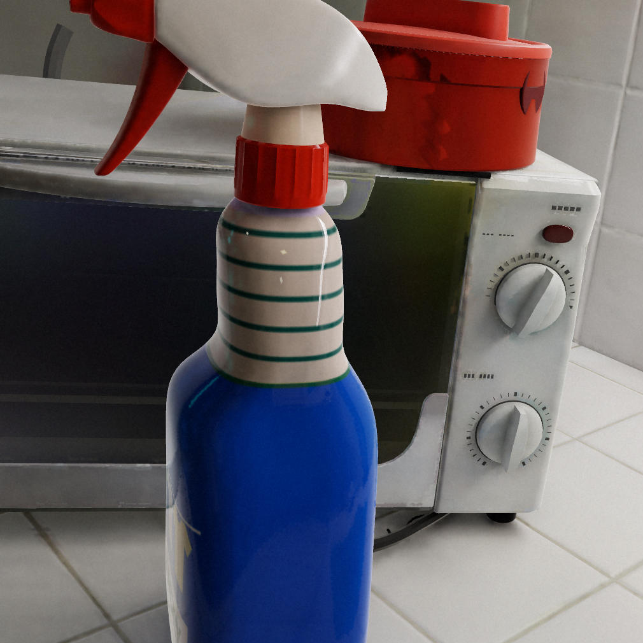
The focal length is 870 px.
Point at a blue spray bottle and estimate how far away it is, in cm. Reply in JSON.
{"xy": [233, 622], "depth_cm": 29.1}
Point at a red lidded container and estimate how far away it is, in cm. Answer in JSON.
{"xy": [468, 25], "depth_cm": 40.3}
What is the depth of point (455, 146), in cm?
38.8
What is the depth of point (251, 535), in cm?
28.5
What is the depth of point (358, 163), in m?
0.39
